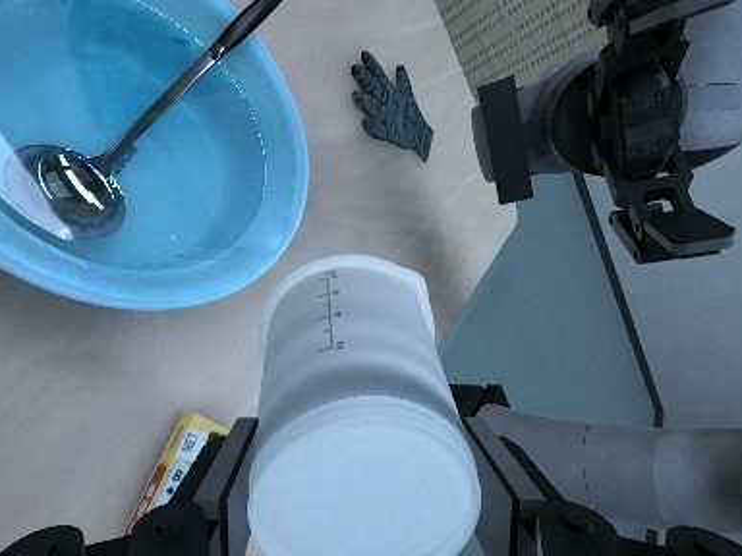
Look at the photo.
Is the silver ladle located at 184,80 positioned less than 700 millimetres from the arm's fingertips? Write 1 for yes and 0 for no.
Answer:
1
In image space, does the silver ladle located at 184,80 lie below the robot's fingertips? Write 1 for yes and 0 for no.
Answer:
0
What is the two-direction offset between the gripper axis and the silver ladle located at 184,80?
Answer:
123 millimetres left, then 175 millimetres up
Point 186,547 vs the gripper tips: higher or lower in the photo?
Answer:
lower
